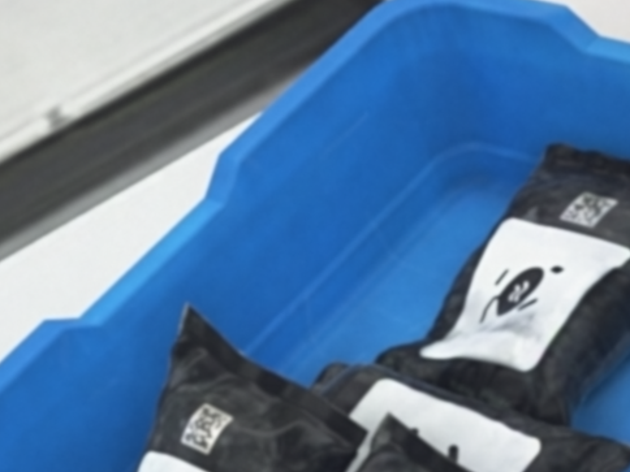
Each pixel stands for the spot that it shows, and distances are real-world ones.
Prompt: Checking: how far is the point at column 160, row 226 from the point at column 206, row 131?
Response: 135.7 centimetres

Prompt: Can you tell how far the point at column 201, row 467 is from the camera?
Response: 77.0 centimetres

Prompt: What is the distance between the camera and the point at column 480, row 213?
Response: 92.2 centimetres

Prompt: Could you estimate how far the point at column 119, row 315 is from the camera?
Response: 83.6 centimetres

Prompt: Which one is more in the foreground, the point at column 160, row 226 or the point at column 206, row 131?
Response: The point at column 160, row 226

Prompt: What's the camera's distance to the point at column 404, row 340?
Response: 88.0 centimetres

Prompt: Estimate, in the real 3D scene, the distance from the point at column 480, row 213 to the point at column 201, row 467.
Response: 19.8 centimetres

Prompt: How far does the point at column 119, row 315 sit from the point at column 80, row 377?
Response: 2.6 centimetres

